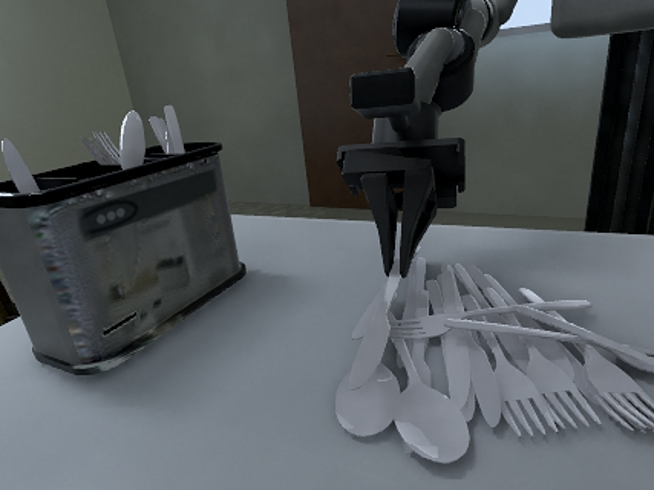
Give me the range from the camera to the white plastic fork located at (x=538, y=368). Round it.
10 in

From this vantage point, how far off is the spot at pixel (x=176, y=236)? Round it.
14 in

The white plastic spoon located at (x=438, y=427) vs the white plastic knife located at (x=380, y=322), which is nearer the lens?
the white plastic spoon

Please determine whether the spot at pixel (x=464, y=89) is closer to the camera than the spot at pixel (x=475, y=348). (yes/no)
no

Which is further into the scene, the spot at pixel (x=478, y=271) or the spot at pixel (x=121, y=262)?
the spot at pixel (x=478, y=271)

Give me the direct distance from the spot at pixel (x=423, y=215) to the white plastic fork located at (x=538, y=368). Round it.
6 in

